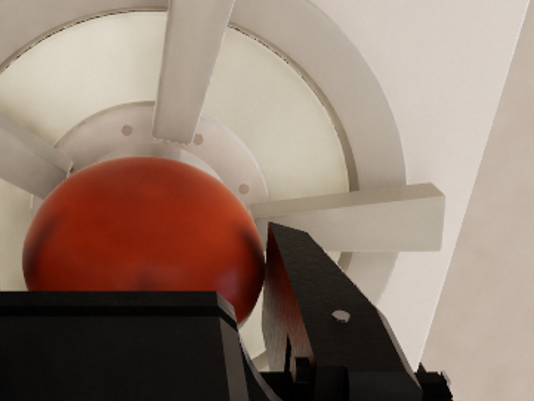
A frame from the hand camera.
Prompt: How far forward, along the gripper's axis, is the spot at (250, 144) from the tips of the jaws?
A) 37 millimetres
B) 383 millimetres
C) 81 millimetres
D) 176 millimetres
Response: A

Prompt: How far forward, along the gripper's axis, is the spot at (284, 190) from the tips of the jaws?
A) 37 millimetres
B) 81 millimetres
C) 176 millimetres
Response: A

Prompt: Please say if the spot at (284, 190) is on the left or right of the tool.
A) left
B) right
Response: B

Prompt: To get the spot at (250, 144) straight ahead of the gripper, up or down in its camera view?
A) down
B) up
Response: B

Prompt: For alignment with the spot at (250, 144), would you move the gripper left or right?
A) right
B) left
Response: A

